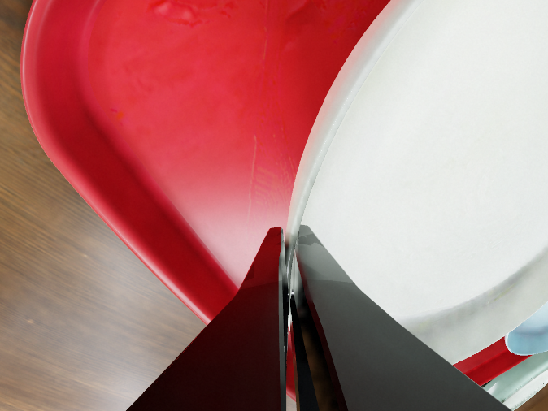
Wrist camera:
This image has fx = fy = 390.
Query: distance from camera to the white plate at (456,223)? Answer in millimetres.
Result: around 127 millimetres
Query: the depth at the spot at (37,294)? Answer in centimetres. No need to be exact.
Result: around 16 centimetres
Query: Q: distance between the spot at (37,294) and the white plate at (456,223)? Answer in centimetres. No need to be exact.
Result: around 18 centimetres
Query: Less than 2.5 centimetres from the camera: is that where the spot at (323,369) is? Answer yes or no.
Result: no
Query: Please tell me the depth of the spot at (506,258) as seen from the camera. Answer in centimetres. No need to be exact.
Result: around 16 centimetres
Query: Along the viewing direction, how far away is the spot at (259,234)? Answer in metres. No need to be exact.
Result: around 0.16 metres
